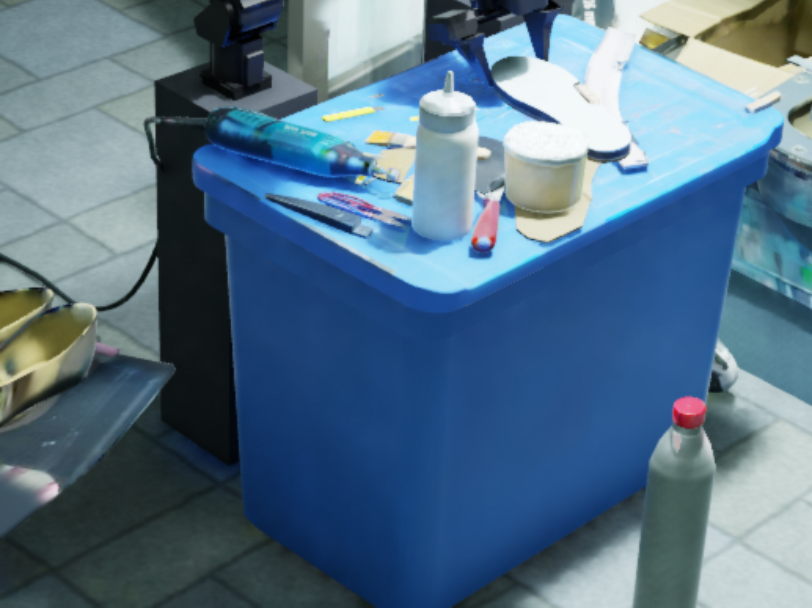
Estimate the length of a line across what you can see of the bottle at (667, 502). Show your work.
Physical size ~ 7.6 cm
Endpoints: (644, 500), (709, 508)
Size in pixels = sqrt((709 - 644)**2 + (508 - 500)**2) = 65 px
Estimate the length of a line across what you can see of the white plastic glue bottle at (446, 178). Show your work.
Physical size ~ 6.7 cm
Endpoints: (414, 176), (475, 180)
Size in pixels = sqrt((475 - 414)**2 + (180 - 176)**2) = 61 px
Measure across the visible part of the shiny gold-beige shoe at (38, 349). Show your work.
Physical size ~ 8.8 cm
Endpoints: (24, 323), (61, 392)
Size in pixels = sqrt((61 - 24)**2 + (392 - 323)**2) = 78 px
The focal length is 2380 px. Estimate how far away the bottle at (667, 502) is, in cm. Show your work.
Distance from the camera = focal length * physical size / size in pixels = 2380 * 7.6 / 65 = 278.3 cm
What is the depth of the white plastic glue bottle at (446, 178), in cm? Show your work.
Distance from the camera = focal length * physical size / size in pixels = 2380 * 6.7 / 61 = 261.4 cm
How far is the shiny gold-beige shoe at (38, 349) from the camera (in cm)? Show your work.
Distance from the camera = focal length * physical size / size in pixels = 2380 * 8.8 / 78 = 268.5 cm
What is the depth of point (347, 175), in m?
2.703
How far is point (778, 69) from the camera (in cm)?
347.8
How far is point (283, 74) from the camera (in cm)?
294.7
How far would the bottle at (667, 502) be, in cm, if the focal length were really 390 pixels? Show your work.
Distance from the camera = focal length * physical size / size in pixels = 390 * 7.6 / 65 = 45.6 cm
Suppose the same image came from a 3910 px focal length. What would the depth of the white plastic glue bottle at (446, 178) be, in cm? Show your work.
Distance from the camera = focal length * physical size / size in pixels = 3910 * 6.7 / 61 = 429.5 cm
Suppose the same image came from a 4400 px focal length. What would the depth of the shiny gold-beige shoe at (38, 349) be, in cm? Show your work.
Distance from the camera = focal length * physical size / size in pixels = 4400 * 8.8 / 78 = 496.4 cm
